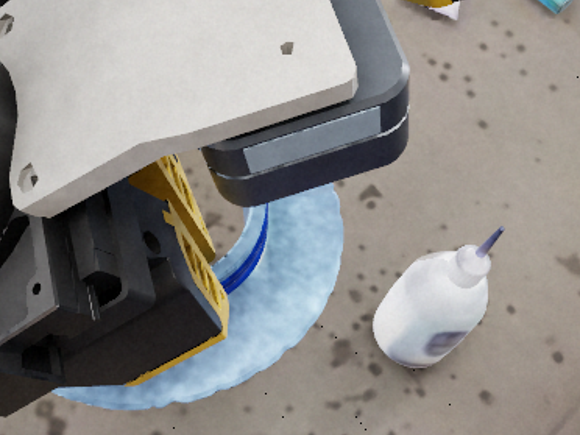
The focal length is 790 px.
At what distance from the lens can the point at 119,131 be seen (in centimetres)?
14.2

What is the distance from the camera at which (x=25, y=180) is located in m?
0.15

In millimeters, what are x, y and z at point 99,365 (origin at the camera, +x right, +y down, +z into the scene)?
(-50, 39, 204)

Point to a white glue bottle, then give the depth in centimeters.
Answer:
(427, 309), 36.8 centimeters

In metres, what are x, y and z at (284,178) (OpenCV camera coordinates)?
(-0.001, -0.008, 0.158)

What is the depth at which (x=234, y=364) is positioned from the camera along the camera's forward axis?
0.831 feet

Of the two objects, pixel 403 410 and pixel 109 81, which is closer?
pixel 109 81

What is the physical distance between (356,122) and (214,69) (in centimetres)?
2.8

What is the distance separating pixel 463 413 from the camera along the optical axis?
406mm

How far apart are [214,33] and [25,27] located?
0.05 meters

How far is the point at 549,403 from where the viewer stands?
1.381 ft

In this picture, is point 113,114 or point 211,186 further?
point 211,186

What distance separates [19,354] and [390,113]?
0.281ft

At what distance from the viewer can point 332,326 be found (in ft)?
1.36

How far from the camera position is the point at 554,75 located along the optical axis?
21.99 inches

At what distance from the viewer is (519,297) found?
453 mm

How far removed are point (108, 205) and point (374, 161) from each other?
0.182ft

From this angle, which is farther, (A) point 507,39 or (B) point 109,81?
(A) point 507,39
